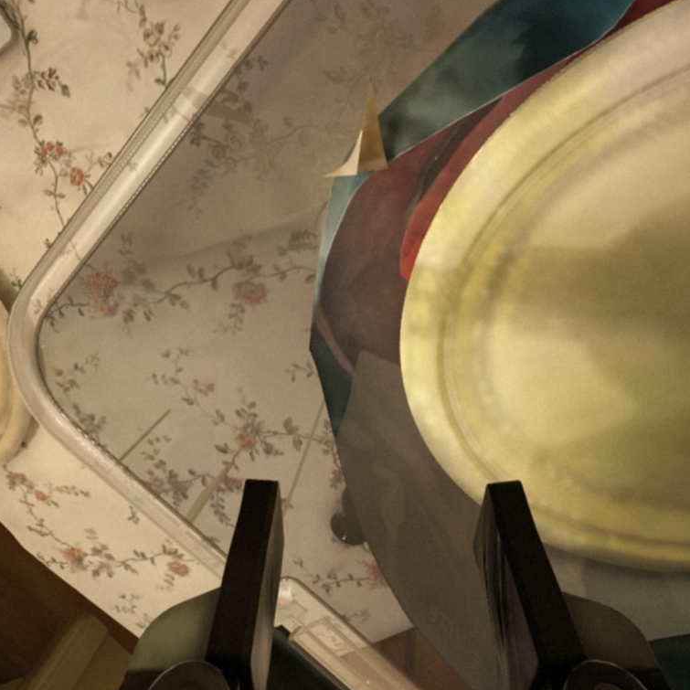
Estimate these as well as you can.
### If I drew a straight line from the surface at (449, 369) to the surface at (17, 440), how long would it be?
The real-world distance between the surface at (449, 369) and the surface at (17, 440) is approximately 41.7 centimeters.

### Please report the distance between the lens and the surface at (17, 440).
Along the camera's viewing axis, the surface at (17, 440) is 45.8 centimeters out.

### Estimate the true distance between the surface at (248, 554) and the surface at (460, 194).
Taking depth into account, the surface at (248, 554) and the surface at (460, 194) are 13.9 centimeters apart.

